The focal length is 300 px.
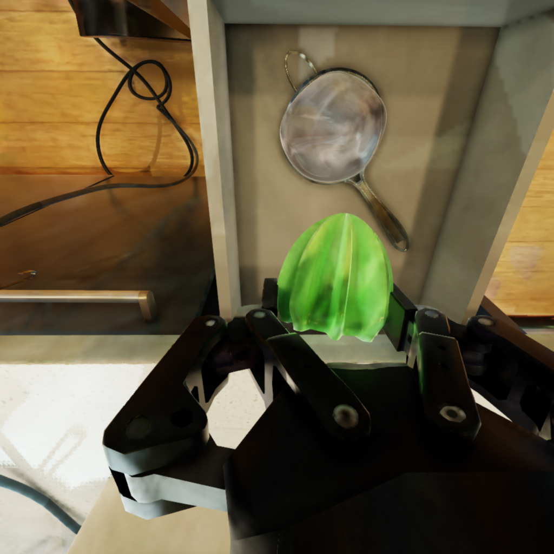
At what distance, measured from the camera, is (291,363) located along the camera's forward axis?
0.088 meters

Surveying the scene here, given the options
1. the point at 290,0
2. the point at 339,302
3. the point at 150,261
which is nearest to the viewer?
the point at 339,302

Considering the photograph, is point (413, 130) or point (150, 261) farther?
point (150, 261)

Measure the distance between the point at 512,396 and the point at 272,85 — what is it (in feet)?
0.978

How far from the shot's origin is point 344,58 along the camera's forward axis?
275 millimetres

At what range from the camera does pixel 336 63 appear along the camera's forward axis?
277 mm

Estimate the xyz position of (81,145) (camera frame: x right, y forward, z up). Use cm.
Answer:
(-64.5, 100.1, 43.4)

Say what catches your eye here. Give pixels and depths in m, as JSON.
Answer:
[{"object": "small mesh strainer", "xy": [331, 146], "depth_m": 0.261}, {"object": "power cord", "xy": [12, 216], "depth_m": 0.358}, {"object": "green lemon reamer", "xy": [340, 283], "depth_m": 0.124}]

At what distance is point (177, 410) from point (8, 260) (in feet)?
1.680

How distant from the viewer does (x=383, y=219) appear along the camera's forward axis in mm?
345

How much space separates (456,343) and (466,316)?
0.262 m

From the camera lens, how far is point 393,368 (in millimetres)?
98

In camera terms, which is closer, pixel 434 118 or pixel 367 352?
pixel 367 352

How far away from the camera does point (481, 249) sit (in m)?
0.291

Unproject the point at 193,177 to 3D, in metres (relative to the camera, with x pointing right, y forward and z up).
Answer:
(-0.259, 0.946, 0.312)

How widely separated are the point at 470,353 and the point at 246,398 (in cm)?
19.6

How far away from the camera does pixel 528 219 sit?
3.781 ft

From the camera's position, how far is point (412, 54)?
27.5cm
